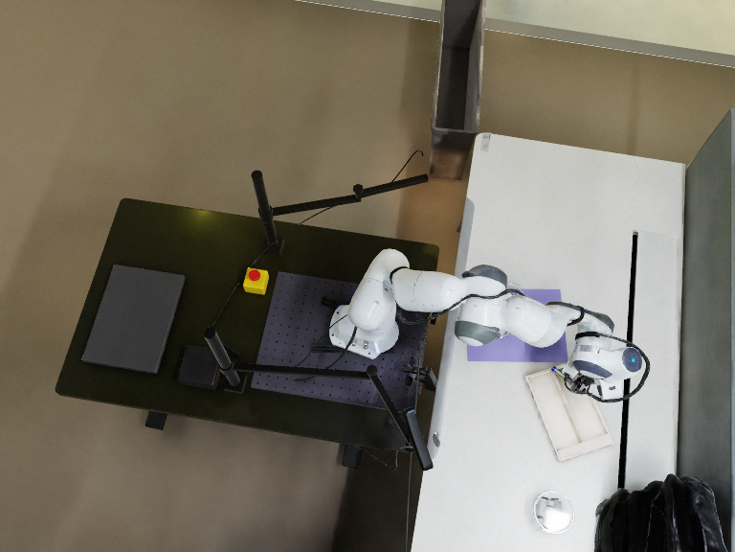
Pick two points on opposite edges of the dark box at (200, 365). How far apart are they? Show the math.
Physical size ≈ 12.6 cm
Opposite edges: (197, 387), (203, 347)
Size in the image = √((203 - 197)² + (387 - 347)²) = 40 px
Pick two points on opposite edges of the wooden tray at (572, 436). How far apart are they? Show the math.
Physical size ≈ 28.2 cm
Opposite edges: (552, 369), (586, 454)
Size in the image = √((586 - 552)² + (454 - 369)²) = 92 px
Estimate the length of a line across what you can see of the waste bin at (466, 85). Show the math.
Physical size ≈ 20.4 cm
Opposite edges: (433, 87), (481, 90)
Size in the image = √((481 - 433)² + (90 - 87)²) = 48 px
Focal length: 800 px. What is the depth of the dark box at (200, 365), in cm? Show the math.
Distance from the camera = focal length · physical size / size in the image = 800 · 12.6 / 40 = 252.0 cm
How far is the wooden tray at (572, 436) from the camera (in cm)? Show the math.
Distance from the camera = focal length · physical size / size in the image = 800 · 28.2 / 92 = 245.2 cm
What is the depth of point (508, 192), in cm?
288.2
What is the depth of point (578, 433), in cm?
250.1
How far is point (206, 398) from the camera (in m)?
2.542
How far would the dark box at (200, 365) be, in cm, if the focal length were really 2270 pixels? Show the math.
Distance from the camera = focal length · physical size / size in the image = 2270 · 12.6 / 40 = 715.0 cm
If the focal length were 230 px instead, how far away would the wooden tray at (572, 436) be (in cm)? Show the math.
Distance from the camera = focal length · physical size / size in the image = 230 · 28.2 / 92 = 70.5 cm
